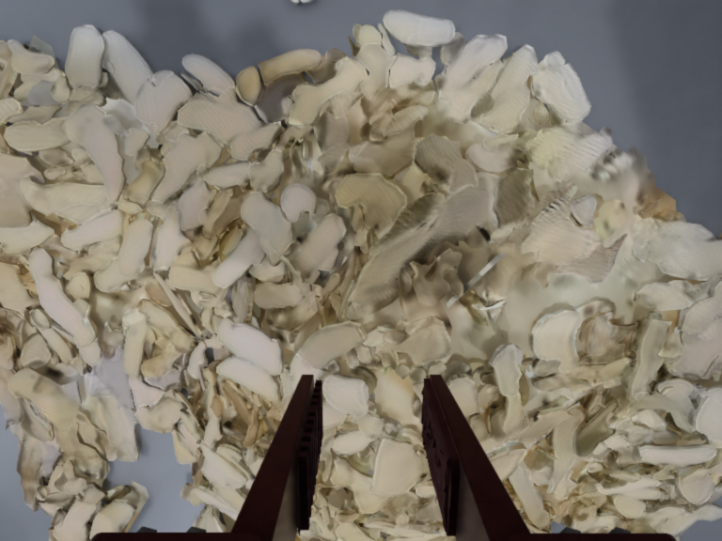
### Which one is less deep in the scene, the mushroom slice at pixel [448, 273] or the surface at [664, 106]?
The mushroom slice at pixel [448, 273].

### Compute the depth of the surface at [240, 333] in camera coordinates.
231 millimeters.

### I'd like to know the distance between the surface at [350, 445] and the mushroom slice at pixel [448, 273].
107 millimeters.

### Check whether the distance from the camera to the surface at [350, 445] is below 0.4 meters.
Yes.

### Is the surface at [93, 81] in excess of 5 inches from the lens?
Yes.

